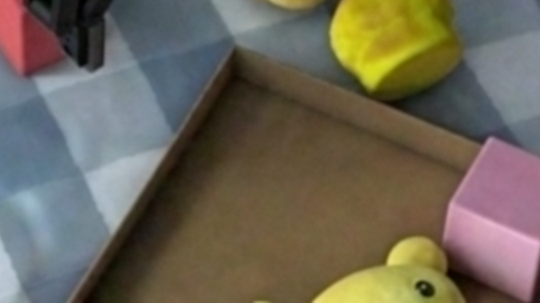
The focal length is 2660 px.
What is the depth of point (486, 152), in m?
1.28
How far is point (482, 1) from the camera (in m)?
1.41
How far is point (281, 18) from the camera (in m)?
1.40
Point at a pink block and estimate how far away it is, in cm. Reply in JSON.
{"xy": [524, 219], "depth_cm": 125.1}
